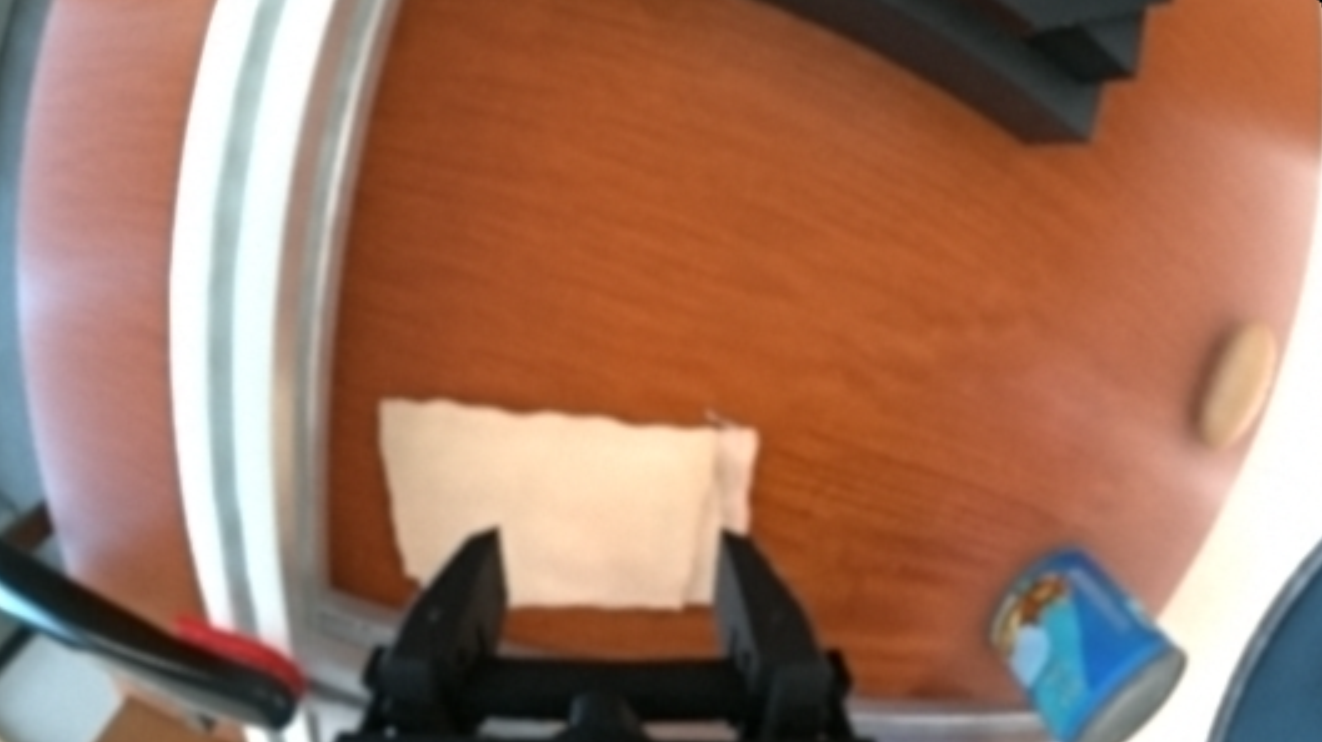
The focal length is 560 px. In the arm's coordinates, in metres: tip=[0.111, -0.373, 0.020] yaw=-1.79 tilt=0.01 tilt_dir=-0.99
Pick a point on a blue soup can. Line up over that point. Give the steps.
Blue soup can: at (1063, 613)
Spot straight below the gripper: (611, 498)
Error right in the picture ≈ 0.184 m
Error up in the picture ≈ -0.047 m
Picture right, in the arm's axes = (cos(yaw), sin(yaw)) = (cos(-1.79), sin(-1.79)) = (-0.217, -0.976)
Picture up, in the arm's axes = (-sin(yaw), cos(yaw)) = (0.976, -0.217)
Move = error right × picture right + error up × picture up = 0.184 × (-0.217, -0.976) + (-0.047) × (0.976, -0.217) = (-0.086, -0.169) m
Goal = tip + move = (0.111, -0.373) + (-0.086, -0.169) = (0.025, -0.542) m
Length of the move = √((-0.086)² + (-0.169)²) = 0.190 m
Already lined up (within 0.02 m)? 0.190 ≥ 0.02, so no
